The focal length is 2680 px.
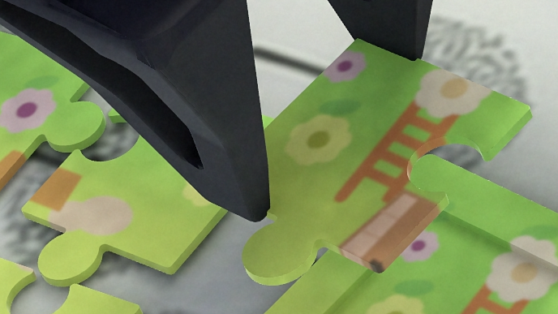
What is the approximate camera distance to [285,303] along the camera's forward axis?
1.666 feet

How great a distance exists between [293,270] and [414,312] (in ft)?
0.162

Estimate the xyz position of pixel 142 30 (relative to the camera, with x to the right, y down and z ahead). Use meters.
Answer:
(-0.020, -0.019, 0.400)

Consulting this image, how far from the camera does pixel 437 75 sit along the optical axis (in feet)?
1.574

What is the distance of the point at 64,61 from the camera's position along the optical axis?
453 millimetres

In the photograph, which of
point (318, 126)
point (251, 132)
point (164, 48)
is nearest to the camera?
point (164, 48)

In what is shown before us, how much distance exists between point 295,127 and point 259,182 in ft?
0.085

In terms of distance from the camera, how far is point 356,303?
0.505m

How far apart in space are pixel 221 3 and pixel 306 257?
0.068 metres

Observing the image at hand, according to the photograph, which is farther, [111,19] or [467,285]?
[467,285]

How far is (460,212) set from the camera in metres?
0.511

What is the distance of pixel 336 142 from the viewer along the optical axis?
476mm

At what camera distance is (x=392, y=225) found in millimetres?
457

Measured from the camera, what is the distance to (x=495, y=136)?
0.465 m

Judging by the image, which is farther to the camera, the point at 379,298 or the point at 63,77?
the point at 63,77

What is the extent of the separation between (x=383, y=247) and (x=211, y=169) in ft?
0.106

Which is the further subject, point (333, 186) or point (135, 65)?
point (333, 186)

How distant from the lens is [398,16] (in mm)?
476

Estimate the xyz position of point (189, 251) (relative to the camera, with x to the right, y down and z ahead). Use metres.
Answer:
(-0.018, 0.019, 0.530)

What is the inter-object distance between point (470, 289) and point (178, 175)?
75 millimetres

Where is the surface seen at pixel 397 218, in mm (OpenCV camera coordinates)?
(20, 11, 458)

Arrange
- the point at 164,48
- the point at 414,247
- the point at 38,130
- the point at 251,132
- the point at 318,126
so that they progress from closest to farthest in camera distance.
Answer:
the point at 164,48 → the point at 251,132 → the point at 318,126 → the point at 414,247 → the point at 38,130

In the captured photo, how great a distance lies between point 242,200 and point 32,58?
0.135 metres
